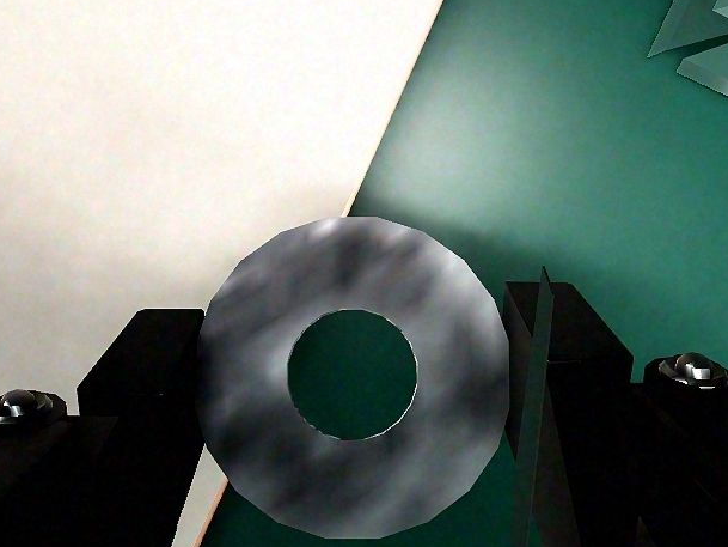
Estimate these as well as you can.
[request] Need depth of pixel (29, 321) from the camera. Use centimeters.
[reply] Approximately 14.2 centimetres.
[request] In terms of depth, which comes first from the camera: the flat ring near (411, 461) or pixel (151, 140)?
[reply] The flat ring near (411, 461).
[request] Ranking pixel (124, 125) and pixel (489, 395) by distance from the camera, which comes out farther?
[reply] Pixel (124, 125).
[request] I'm trying to figure out how much farther back pixel (324, 98) is than pixel (367, 493). Any idea? Use centimeters.
[reply] Approximately 5.5 centimetres.
